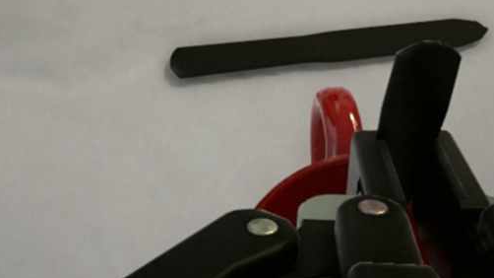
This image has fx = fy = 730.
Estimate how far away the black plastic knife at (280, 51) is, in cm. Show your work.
Real span ~ 15.6 cm
Opposite edges: (169, 63), (487, 30)
Span in the image = sqrt((487 - 169)**2 + (63 - 30)**2) = 320 px
Depth = focal length * real span / span in the image = 730 * 15.6 / 320 = 35.6 cm
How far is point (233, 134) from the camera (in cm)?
34.0
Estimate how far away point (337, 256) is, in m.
0.118
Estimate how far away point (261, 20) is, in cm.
36.2
